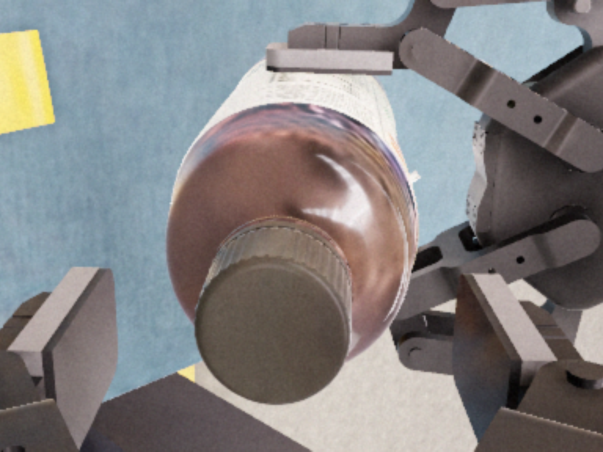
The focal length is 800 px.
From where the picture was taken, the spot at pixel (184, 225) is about 17.5 centimetres away.
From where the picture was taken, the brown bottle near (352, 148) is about 17.6 centimetres away.
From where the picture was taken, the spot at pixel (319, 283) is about 14.1 centimetres away.
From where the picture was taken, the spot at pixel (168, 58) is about 43.3 centimetres away.
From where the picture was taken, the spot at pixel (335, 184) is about 16.9 centimetres away.
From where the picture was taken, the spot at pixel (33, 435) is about 8.3 centimetres away.
